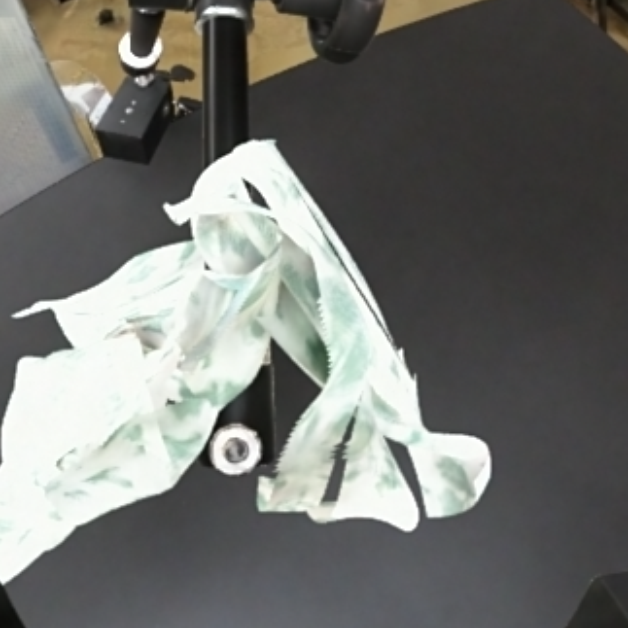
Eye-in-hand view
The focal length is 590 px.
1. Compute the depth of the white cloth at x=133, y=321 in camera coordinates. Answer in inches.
8.7in
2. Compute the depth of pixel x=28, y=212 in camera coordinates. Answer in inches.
17.0in
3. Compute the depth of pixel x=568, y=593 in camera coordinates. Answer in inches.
13.8in
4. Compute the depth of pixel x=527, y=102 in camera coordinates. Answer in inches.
21.1in
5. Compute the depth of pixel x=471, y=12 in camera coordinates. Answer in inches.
23.2in
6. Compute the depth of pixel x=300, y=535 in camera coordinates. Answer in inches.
13.9in
